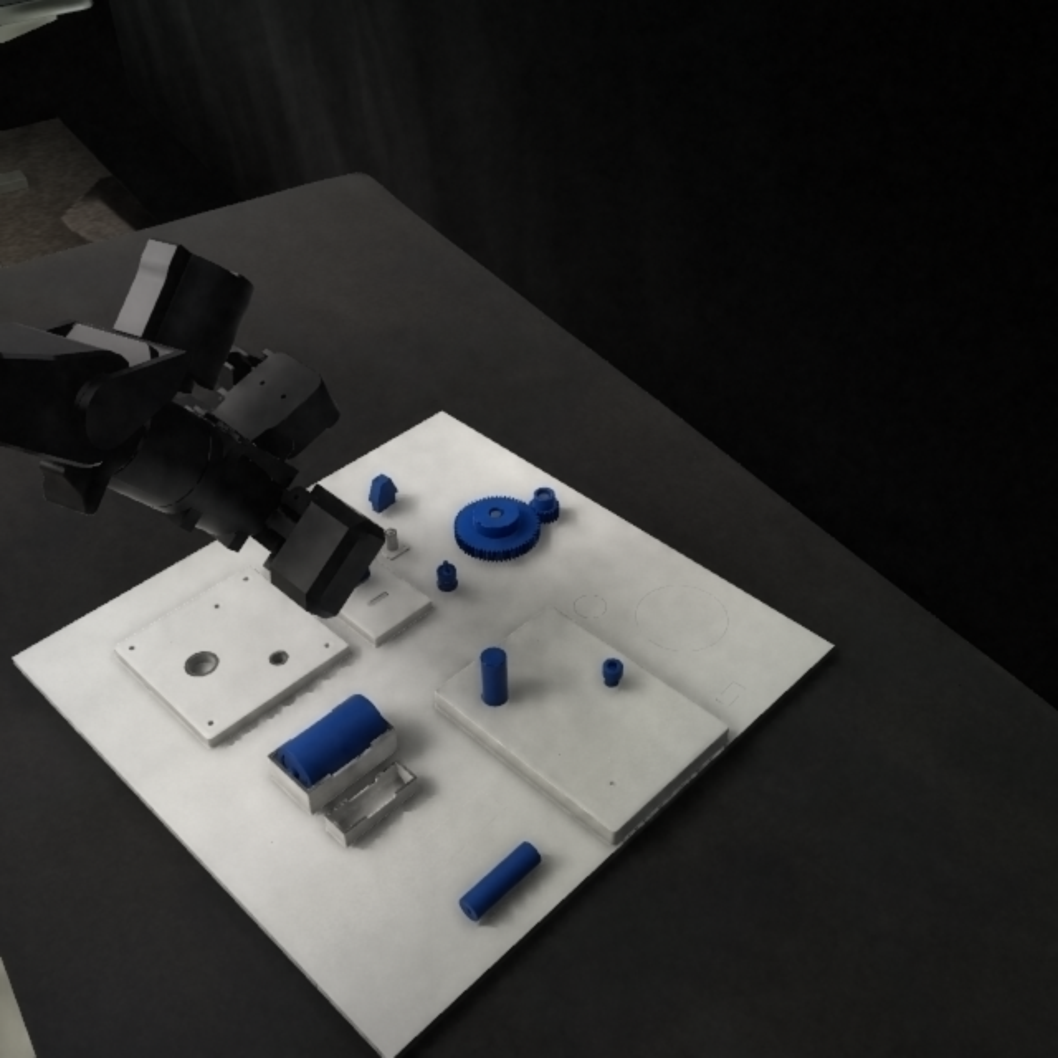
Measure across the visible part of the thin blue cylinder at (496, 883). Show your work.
Real span ≈ 5.2 cm
Opposite edges: (464, 913), (535, 848)
Span in the image = sqrt((535 - 464)^2 + (913 - 848)^2) = 96 px
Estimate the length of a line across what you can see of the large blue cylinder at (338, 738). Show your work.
Real span ≈ 6.1 cm
Opposite edges: (291, 772), (378, 710)
Span in the image = sqrt((378 - 291)^2 + (772 - 710)^2) = 107 px
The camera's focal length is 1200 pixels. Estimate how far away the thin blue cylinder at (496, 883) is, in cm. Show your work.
Distance = focal length * real span / span in the image = 1200 * 5.2 / 96 = 65.0 cm
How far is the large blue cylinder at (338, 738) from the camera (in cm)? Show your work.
Distance = focal length * real span / span in the image = 1200 * 6.1 / 107 = 68.4 cm
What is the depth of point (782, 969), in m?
0.623
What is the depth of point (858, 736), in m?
0.738
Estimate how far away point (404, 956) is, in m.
0.624
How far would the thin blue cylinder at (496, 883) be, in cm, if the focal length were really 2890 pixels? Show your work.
Distance = focal length * real span / span in the image = 2890 * 5.2 / 96 = 156.5 cm
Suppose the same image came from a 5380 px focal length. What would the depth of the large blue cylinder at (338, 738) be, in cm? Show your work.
Distance = focal length * real span / span in the image = 5380 * 6.1 / 107 = 306.7 cm
